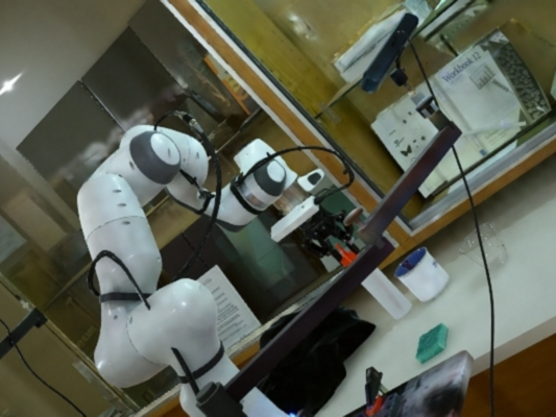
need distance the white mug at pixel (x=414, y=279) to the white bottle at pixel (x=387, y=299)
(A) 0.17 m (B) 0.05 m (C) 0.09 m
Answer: C
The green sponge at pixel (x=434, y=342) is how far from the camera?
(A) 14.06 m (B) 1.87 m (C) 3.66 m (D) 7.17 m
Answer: B
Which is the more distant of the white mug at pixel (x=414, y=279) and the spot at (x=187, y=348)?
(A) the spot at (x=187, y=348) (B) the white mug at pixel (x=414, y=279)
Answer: B
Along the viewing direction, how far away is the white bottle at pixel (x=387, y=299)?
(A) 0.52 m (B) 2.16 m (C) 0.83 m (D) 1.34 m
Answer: B
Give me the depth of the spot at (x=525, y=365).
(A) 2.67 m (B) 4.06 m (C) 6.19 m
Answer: A
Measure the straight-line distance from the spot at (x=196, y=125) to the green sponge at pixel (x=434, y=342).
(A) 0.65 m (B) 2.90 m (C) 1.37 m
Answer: A
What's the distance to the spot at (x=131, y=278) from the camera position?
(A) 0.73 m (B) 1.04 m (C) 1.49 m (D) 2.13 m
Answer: C
